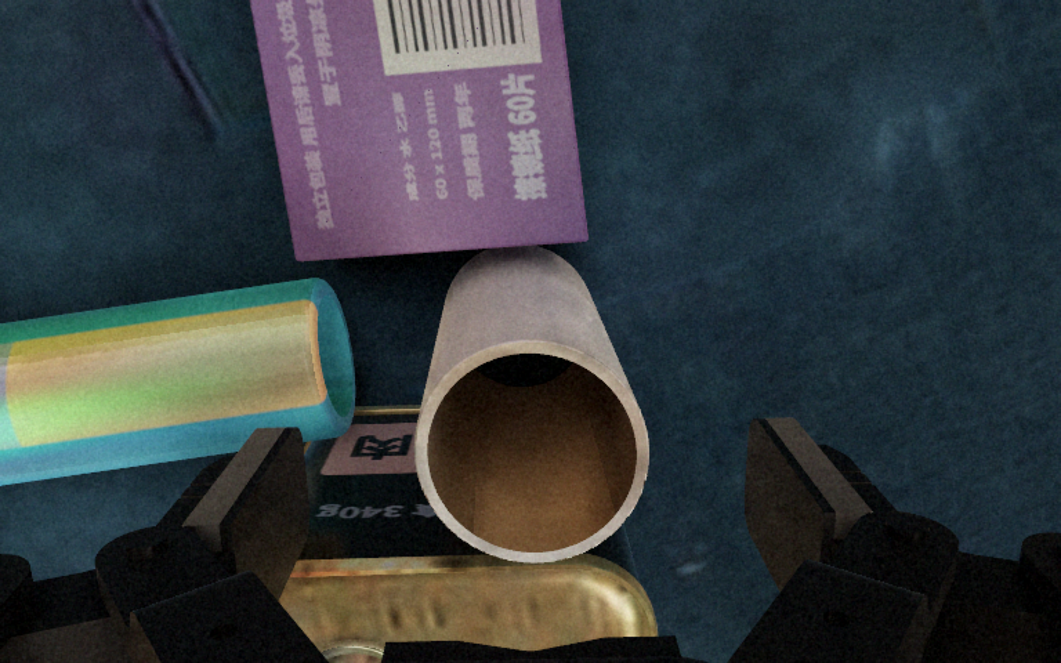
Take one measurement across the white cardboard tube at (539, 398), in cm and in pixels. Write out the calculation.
Real size ~ 4.3 cm
Endpoints: (414, 453), (620, 364)
Size in the image = sqrt((620 - 414)**2 + (453 - 364)**2) = 224 px
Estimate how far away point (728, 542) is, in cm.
27.7
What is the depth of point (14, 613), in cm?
9.7
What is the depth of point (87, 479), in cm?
26.5
